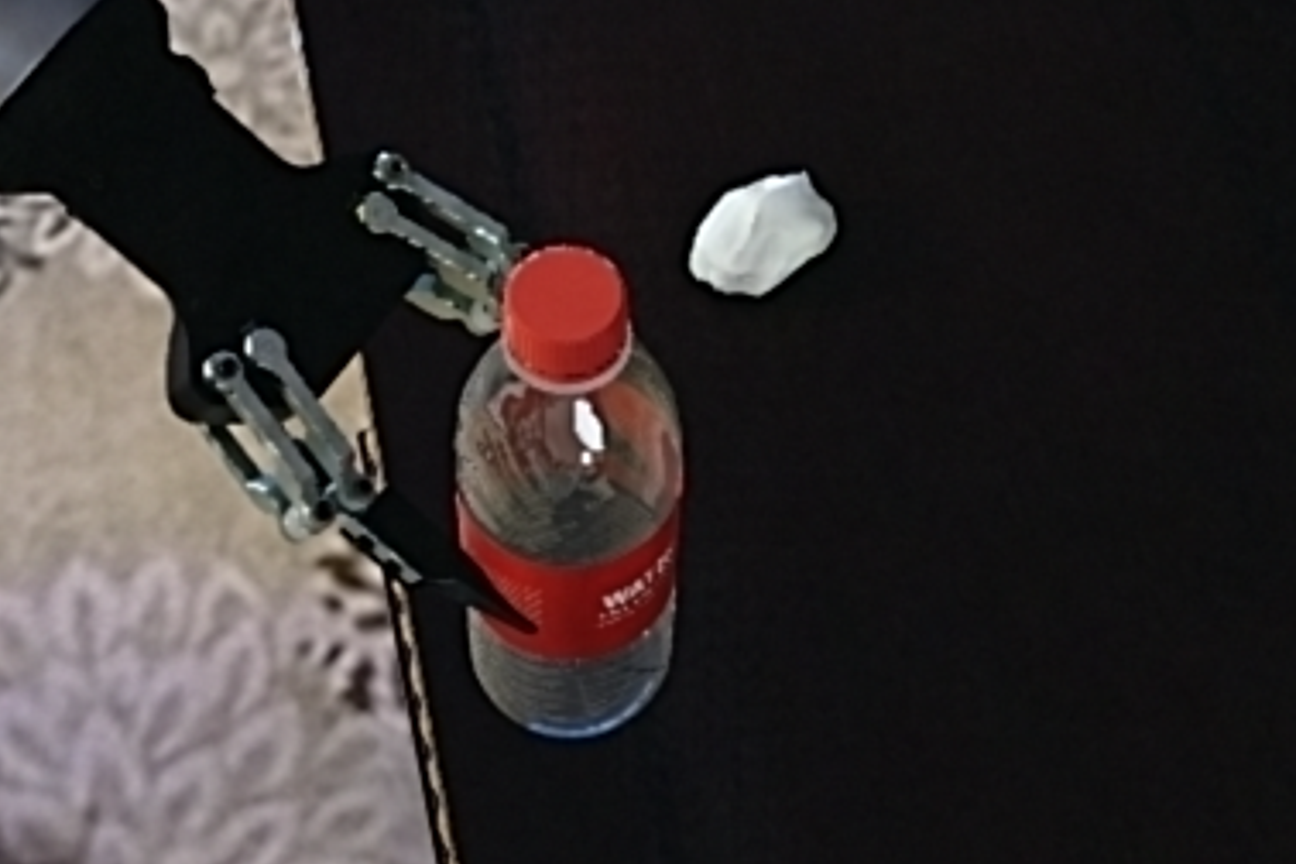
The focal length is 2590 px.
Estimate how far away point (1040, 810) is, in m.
0.95
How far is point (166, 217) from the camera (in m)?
0.68
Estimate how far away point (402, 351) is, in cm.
104.4
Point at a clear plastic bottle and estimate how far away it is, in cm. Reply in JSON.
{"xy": [529, 450], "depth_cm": 65.5}
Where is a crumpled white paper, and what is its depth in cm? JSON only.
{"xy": [752, 248], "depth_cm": 103.2}
